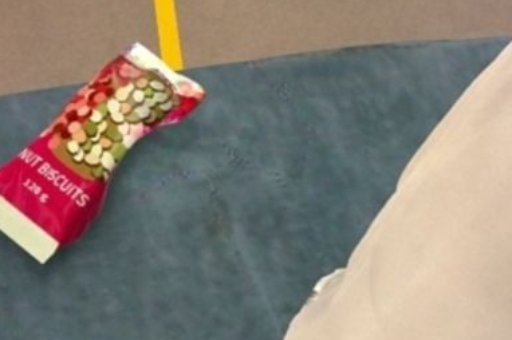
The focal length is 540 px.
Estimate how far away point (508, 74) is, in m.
0.086
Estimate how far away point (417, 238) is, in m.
0.089
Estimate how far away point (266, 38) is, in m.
1.341
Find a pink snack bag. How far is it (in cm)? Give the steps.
Pixel: (34, 202)
Opposite edges: (8, 236), (164, 62)
Span in pixels = √((164 - 8)² + (236 - 62)²) = 234 px
Actual span ≈ 15.9 cm
Distance = focal length × actual span / span in pixels = 540 × 15.9 / 234 = 36.7 cm
